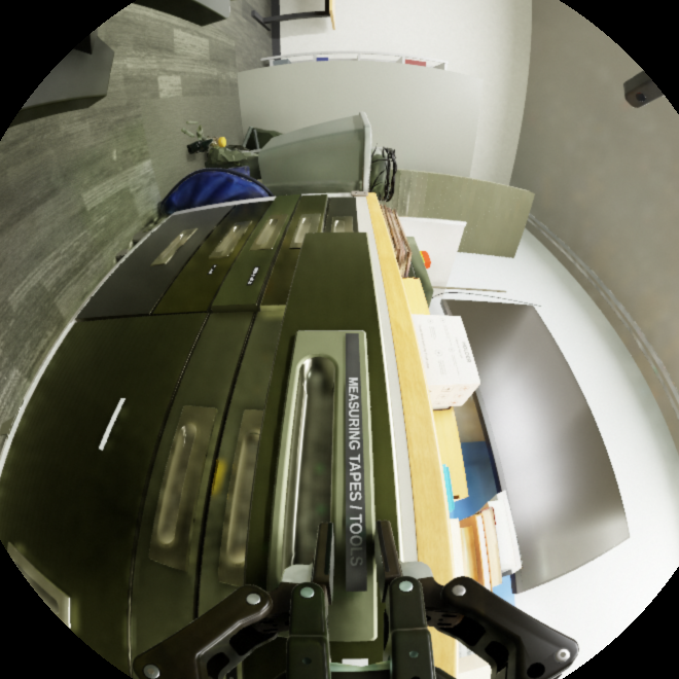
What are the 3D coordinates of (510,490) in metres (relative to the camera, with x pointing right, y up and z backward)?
(0.607, -0.539, -0.748)

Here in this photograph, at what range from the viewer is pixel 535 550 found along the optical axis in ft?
1.879

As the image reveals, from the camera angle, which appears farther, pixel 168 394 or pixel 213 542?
pixel 168 394

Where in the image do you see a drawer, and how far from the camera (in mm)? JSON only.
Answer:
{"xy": [222, 350], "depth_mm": 387}

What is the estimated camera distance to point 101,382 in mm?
341

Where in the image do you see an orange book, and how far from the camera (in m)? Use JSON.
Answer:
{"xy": [478, 537], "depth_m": 0.356}

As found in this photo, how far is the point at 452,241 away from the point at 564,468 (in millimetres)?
1293

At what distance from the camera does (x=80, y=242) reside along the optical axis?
0.576 m

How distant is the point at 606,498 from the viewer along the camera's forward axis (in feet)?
2.023

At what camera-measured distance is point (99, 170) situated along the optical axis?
1.873ft

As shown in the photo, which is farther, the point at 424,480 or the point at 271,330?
the point at 271,330

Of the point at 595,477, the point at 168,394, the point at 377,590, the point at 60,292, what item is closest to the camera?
the point at 377,590

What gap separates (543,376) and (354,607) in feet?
4.572

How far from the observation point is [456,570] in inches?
12.94

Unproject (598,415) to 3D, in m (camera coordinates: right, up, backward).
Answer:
(1.527, -0.449, -1.077)

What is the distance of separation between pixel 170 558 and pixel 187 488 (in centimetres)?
8.6

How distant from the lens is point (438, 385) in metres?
0.365

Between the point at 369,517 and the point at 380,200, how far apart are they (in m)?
1.178

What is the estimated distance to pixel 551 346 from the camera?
120.1cm
